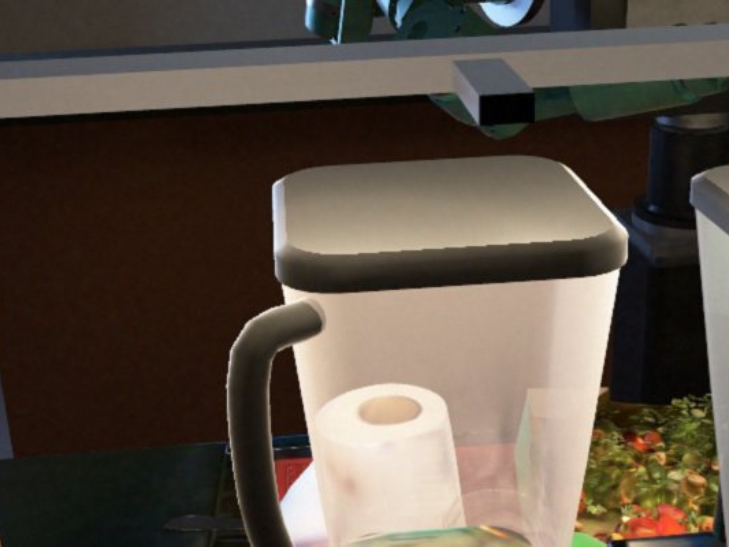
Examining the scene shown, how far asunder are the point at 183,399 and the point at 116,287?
0.277m

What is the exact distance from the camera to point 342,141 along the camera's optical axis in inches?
90.63

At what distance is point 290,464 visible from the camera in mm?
1189

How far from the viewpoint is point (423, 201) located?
1.922ft

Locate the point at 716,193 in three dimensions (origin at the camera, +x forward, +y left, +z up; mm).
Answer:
(614, -180, 41)

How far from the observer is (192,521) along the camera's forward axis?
3.518 ft

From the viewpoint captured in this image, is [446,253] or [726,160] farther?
[726,160]

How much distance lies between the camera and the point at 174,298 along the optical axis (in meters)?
2.389

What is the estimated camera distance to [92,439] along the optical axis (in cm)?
248.6

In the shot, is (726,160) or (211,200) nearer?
(726,160)

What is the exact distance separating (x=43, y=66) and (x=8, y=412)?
207.7cm

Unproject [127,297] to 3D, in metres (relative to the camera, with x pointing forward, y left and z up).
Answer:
(2.379, 0.465, -0.047)

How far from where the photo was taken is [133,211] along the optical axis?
2317 mm

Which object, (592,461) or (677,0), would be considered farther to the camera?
(677,0)

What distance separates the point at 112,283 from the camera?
93.16 inches

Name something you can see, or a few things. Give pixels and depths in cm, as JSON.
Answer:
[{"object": "dark grey utensil", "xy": [220, 524], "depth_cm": 106.9}, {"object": "blender jug", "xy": [480, 357], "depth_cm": 53.9}]

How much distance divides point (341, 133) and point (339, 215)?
1742mm

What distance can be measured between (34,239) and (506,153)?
92.3 centimetres
